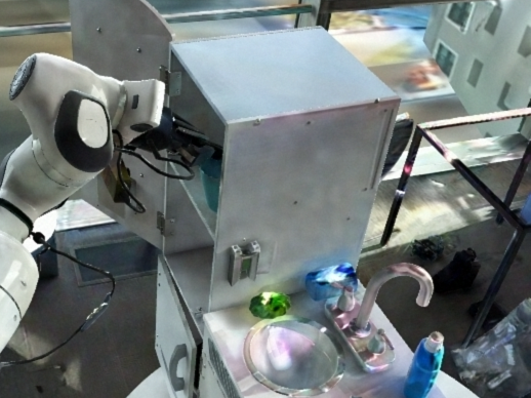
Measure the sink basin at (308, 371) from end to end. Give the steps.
True span ~ 16.7 cm
Opposite edges: (243, 355), (345, 355)
Span in pixels = 345 - 243 = 102 px
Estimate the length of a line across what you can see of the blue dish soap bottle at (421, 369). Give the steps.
True span ~ 4.0 cm
Opposite edges: (410, 366), (436, 375)
Span in pixels = sqrt((436 - 410)**2 + (375 - 366)**2) = 28 px
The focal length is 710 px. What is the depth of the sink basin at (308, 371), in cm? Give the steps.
Distance = focal length * true span / span in pixels = 710 * 16.7 / 102 = 116.2 cm
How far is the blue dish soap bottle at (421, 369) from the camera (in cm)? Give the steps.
Distance = focal length * true span / span in pixels = 710 * 4.0 / 28 = 101.4 cm
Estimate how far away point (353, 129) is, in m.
1.068
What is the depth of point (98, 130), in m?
0.916
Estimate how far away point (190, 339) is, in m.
1.289
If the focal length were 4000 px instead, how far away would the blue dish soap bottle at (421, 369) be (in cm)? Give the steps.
Distance = focal length * true span / span in pixels = 4000 * 4.0 / 28 = 571.4 cm
